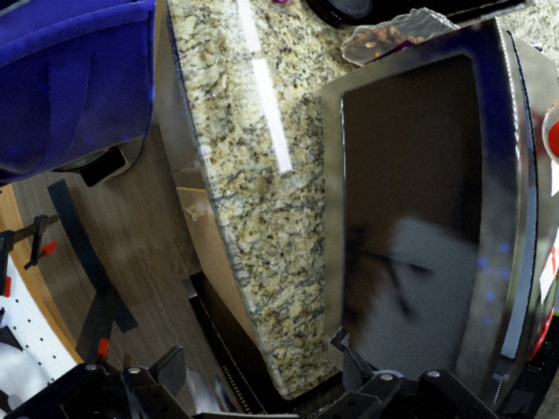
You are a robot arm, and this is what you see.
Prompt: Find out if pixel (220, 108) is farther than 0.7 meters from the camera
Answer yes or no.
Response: no

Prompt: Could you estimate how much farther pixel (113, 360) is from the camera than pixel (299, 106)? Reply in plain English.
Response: The gap is 0.699 meters.

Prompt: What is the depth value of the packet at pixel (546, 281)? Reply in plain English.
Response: Approximately 0.237 meters.

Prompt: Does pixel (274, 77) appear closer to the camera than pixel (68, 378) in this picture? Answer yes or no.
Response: no

